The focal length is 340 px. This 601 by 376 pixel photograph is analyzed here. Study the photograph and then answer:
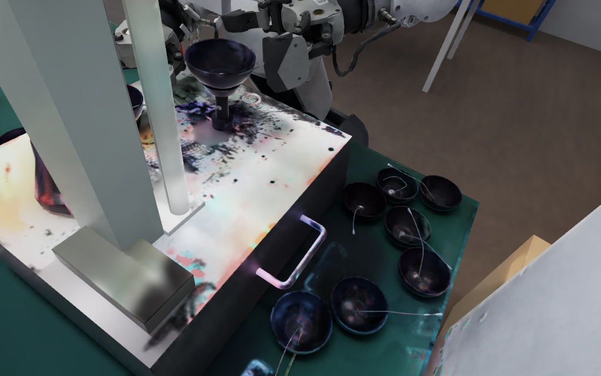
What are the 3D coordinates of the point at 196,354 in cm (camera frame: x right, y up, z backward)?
(-10.2, -16.2, -33.2)

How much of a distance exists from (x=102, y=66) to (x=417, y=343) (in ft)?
1.531

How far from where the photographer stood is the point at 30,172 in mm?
356

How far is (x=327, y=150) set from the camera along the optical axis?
0.447 m

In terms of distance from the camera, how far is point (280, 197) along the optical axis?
0.381 meters

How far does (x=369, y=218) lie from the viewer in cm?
55.7

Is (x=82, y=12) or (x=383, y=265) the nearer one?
(x=82, y=12)

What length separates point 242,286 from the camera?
360 millimetres

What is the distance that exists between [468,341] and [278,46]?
41.1 cm

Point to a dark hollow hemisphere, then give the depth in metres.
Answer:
(204, 58), 0.406 metres

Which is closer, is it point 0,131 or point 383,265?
point 383,265

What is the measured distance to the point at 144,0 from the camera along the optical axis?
19.4cm

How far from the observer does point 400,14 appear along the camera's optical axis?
1.342ft

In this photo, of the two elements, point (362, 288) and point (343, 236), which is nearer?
point (362, 288)

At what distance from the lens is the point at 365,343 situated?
446 mm

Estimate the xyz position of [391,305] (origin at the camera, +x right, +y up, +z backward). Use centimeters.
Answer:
(13.1, -16.8, -48.8)

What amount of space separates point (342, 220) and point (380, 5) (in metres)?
0.326

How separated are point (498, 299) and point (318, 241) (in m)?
0.223
